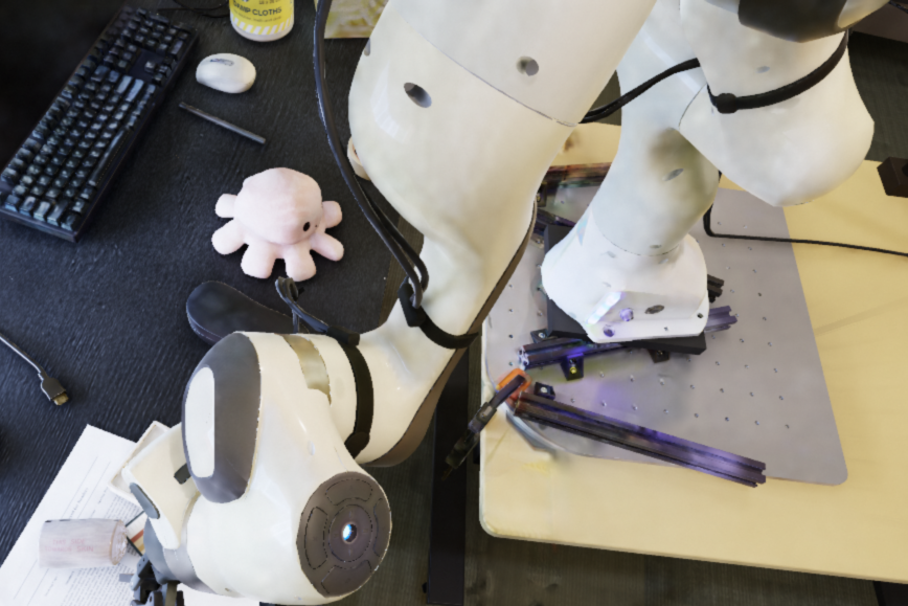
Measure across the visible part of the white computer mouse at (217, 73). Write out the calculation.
Real size ≈ 9.2 cm
Opposite edges: (196, 73), (254, 73)
Size in the image = 254 - 196 = 58 px
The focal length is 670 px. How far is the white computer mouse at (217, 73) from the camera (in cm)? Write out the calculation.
Distance = focal length × real size / size in the image = 670 × 9.2 / 58 = 106.3 cm
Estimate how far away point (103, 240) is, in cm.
92.6
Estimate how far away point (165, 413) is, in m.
0.82
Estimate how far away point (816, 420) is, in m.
0.88
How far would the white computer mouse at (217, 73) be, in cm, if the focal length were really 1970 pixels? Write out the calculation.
Distance = focal length × real size / size in the image = 1970 × 9.2 / 58 = 312.5 cm
